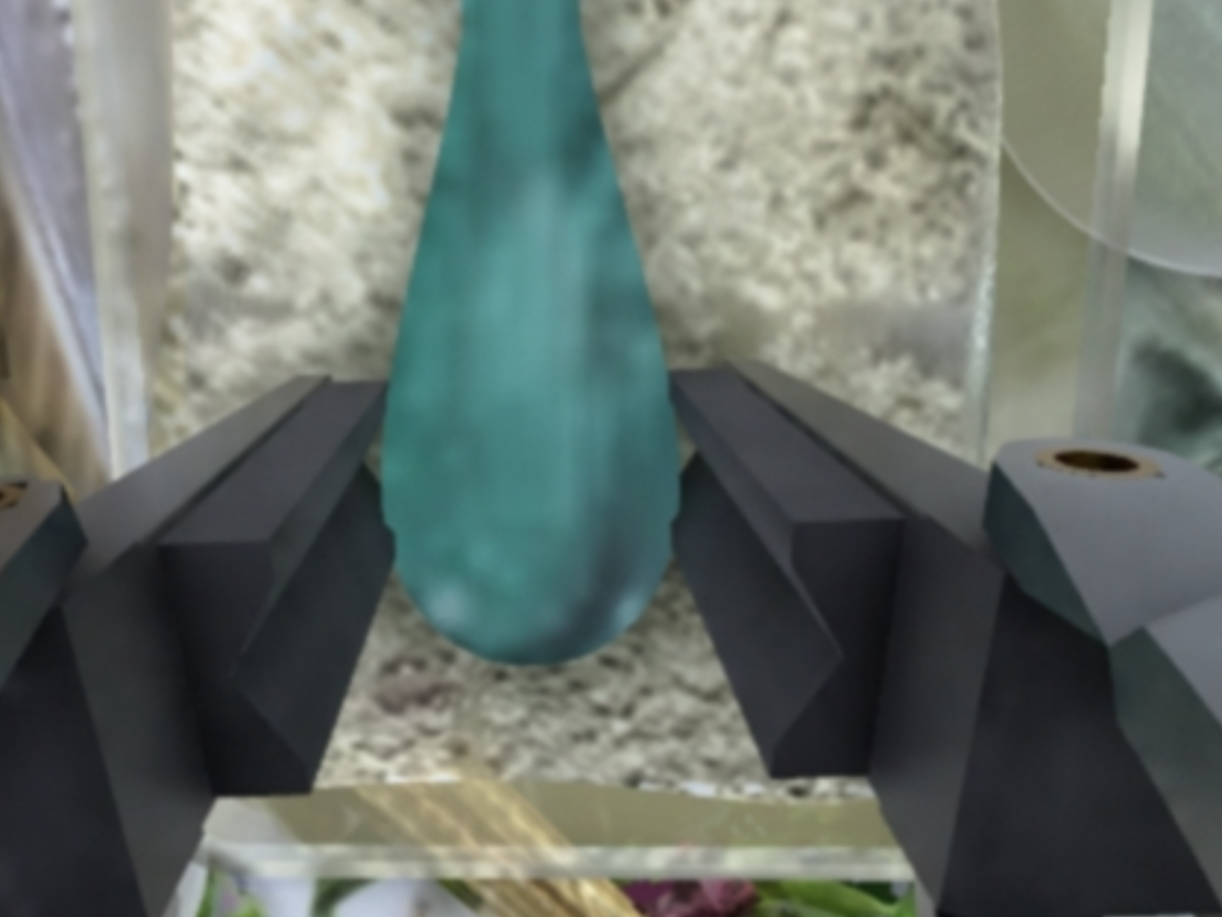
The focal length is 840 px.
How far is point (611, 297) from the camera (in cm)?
10.7
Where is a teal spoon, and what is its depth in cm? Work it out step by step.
Position in the image: (496, 364)
Edges: (407, 292), (646, 292)
Size in pixels = 646 - 407 = 239 px
Real size ≈ 3.0 cm
Depth = focal length × real size / size in pixels = 840 × 3.0 / 239 = 10.5 cm
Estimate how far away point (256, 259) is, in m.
0.115
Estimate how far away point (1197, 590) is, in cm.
3.4
